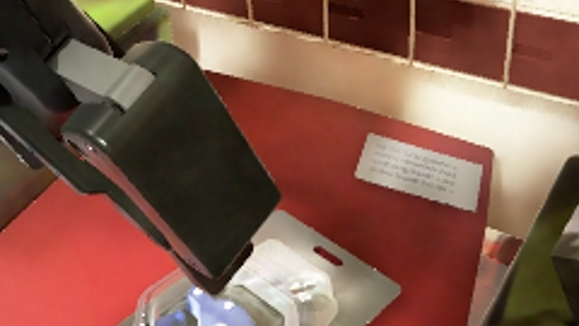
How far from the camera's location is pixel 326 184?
0.448 m

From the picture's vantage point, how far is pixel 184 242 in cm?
18.1

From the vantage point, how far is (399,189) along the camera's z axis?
443mm

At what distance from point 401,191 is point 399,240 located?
0.125 ft

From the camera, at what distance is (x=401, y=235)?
420 mm

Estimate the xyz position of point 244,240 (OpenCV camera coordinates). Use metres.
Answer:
(-0.011, 0.019, 0.196)

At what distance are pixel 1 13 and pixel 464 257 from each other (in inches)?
11.74

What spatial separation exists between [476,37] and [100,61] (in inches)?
11.47

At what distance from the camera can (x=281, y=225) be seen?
1.351ft

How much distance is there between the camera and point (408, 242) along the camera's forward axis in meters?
0.416

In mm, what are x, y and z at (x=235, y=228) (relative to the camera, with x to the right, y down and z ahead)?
(-13, 15, 191)

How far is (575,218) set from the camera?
336 millimetres

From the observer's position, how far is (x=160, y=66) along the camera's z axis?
0.161m

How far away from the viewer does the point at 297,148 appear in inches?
18.60

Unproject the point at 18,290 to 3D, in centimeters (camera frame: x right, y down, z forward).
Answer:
(-12.9, 6.1, 37.4)
